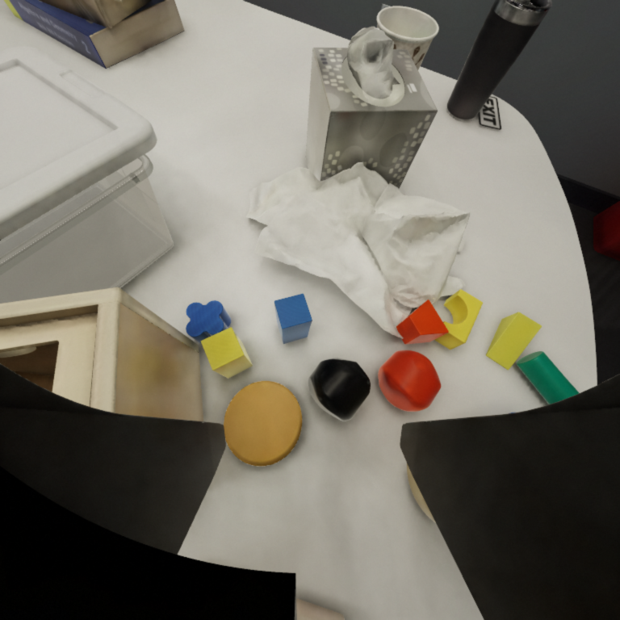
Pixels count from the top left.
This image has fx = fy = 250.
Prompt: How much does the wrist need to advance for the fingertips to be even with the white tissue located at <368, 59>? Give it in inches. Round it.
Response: roughly 9 in

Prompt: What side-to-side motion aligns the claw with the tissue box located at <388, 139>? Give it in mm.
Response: right by 86 mm

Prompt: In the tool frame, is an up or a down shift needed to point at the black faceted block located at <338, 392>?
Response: down

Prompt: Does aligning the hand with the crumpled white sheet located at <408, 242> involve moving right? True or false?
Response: true

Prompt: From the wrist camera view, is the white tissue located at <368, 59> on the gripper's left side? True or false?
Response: false

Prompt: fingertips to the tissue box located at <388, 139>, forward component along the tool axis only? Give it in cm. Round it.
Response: roughly 23 cm

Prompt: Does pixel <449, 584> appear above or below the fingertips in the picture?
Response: below

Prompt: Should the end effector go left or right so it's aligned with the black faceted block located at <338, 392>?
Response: right

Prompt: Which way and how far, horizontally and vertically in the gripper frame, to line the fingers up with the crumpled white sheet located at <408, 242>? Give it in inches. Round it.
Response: right by 4 in, up by 3 in

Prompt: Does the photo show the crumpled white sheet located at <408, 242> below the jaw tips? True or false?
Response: false

